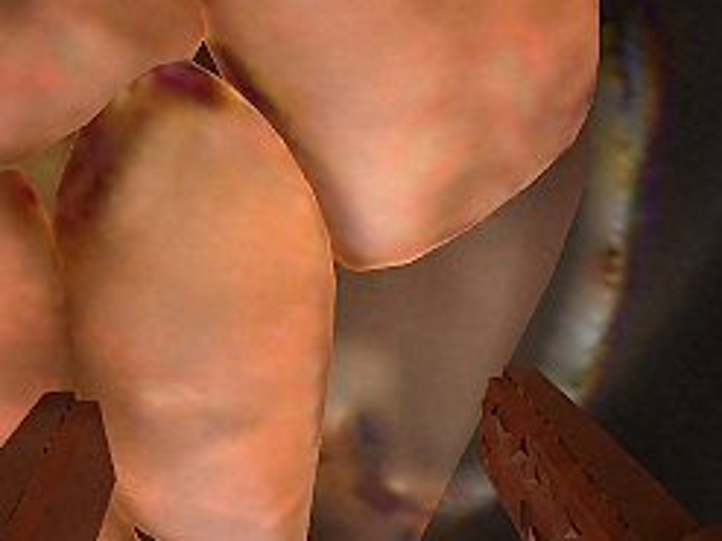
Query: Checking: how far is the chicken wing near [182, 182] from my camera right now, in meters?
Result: 0.052m, roughly.
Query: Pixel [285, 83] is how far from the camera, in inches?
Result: About 2.1in.
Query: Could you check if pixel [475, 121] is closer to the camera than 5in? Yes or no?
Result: yes
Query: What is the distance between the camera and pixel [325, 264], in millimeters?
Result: That's 64mm.
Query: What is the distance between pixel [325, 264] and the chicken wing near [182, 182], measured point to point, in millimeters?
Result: ~20mm
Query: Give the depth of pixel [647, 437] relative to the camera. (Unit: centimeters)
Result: Roughly 9.1cm.
